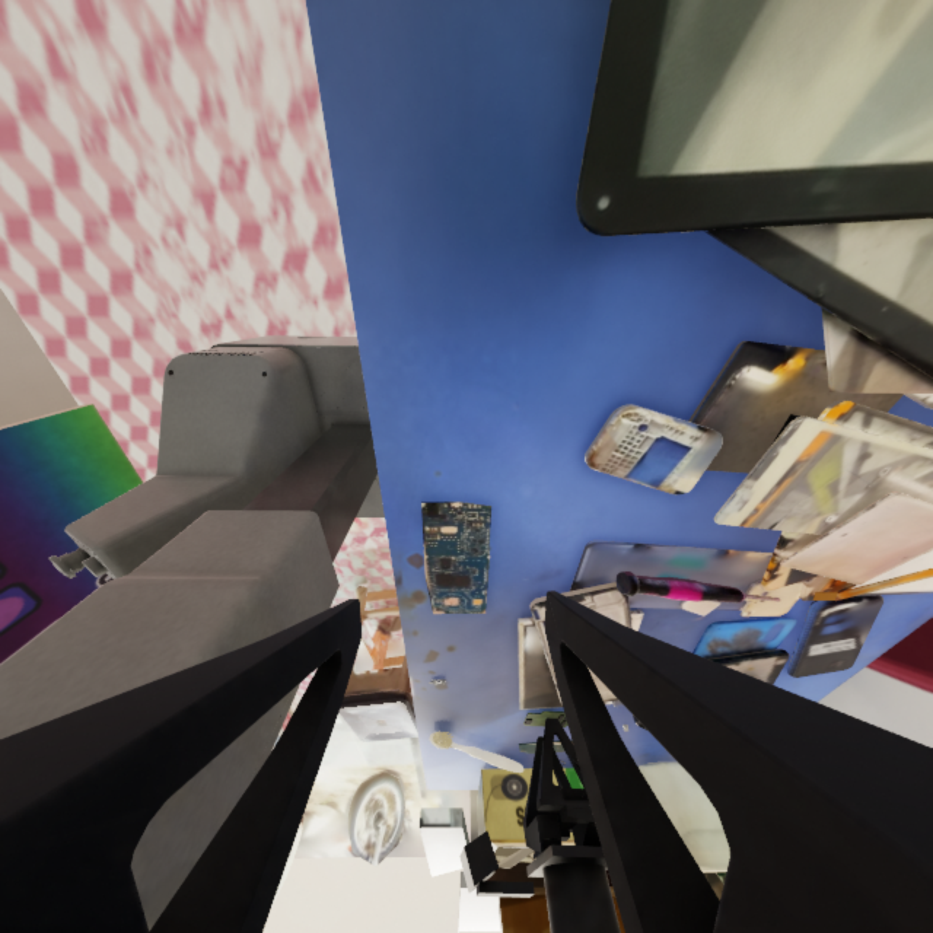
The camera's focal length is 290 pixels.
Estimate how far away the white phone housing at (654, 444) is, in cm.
17.6
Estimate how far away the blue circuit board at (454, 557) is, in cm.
21.9
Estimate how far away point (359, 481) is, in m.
0.614
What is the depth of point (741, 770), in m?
0.029
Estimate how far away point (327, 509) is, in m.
0.469
